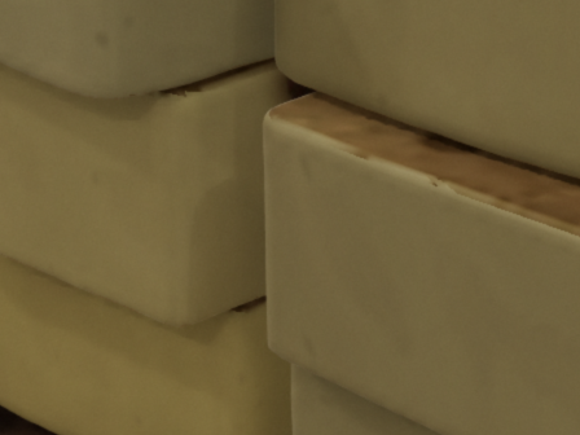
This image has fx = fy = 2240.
From the viewpoint of this photo, the spot at pixel (x=528, y=426) is 37.1 centimetres away.
The distance separating the spot at pixel (x=367, y=11) and the spot at pixel (x=316, y=312) is roughly 5.5 centimetres.
The camera is separated from the spot at pixel (x=175, y=110) by 41.1 centimetres.
The distance between the lens and the spot at pixel (x=528, y=359) is 36.7 centimetres.
Between the spot at pixel (x=1, y=165) and the spot at pixel (x=367, y=11), the one that lies farther from the camera is the spot at pixel (x=1, y=165).
Straight-line distance, the spot at pixel (x=1, y=165) to the spot at pixel (x=458, y=163): 11.3 centimetres.
Measured point to point, the spot at pixel (x=528, y=359) and the spot at pixel (x=528, y=426) are 1.2 centimetres apart.
Along the camera's viewing axis, the spot at pixel (x=458, y=163) is 37.7 centimetres out.
